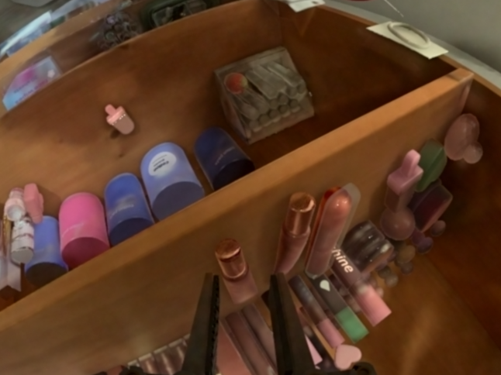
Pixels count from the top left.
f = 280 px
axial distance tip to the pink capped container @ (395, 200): 97 mm
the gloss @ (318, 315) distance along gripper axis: 64 mm
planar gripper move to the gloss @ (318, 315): 76 mm to the right, 97 mm down
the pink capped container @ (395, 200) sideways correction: 147 mm to the right
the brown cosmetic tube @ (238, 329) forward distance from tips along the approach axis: 64 mm
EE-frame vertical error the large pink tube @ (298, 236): 16 mm up
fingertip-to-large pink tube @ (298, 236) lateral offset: 36 mm to the right
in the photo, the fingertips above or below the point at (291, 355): above
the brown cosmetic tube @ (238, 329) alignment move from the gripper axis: 2 mm to the left, 113 mm down
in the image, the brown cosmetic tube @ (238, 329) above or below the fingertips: below
